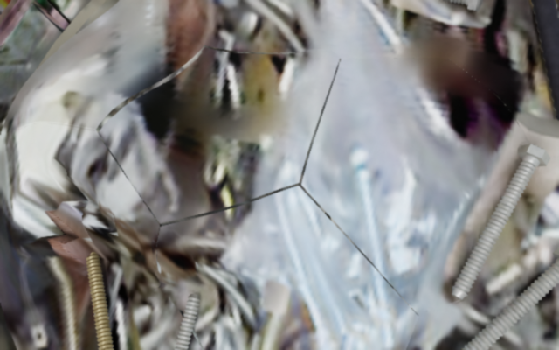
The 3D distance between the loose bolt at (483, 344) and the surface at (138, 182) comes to ten centimetres.
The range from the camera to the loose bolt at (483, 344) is fourteen centimetres.
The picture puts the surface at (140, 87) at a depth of seventeen centimetres.
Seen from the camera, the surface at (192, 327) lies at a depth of seventeen centimetres.
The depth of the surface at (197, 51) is eighteen centimetres.
